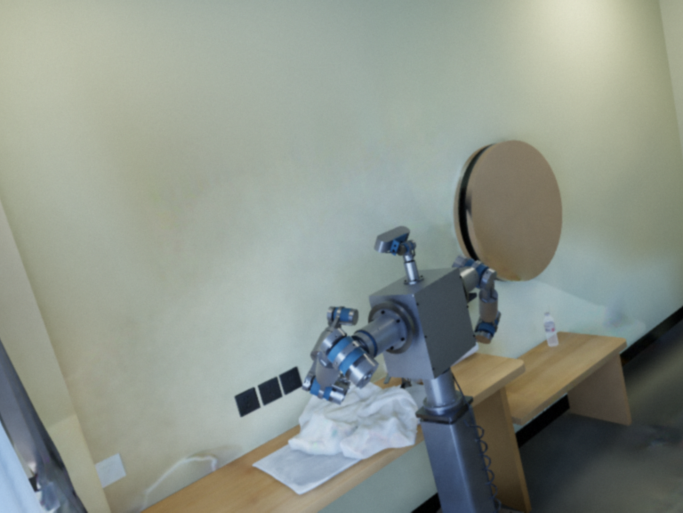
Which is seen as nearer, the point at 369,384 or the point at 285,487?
the point at 285,487

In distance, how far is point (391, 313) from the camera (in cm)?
178.6

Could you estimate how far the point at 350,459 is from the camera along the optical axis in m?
2.08

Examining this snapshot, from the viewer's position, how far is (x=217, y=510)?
2.01 m

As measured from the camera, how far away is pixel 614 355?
3065mm

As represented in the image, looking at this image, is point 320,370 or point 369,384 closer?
point 320,370

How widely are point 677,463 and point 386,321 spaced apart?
6.423ft

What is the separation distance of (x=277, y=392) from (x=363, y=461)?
530 millimetres

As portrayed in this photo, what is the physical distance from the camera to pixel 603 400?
3290mm

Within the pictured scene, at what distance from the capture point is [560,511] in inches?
105.59

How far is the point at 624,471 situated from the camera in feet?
9.29

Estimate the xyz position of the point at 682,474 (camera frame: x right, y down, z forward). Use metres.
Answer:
(1.586, 1.014, 2.692)

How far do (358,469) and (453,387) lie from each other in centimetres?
42.4

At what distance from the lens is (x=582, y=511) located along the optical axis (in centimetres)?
264.0

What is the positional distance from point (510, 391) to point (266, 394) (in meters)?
1.25

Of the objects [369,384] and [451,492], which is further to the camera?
[369,384]

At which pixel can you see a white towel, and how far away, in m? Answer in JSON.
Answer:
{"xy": [324, 467], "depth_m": 2.077}

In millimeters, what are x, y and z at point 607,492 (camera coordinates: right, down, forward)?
(1238, 1100, 2714)
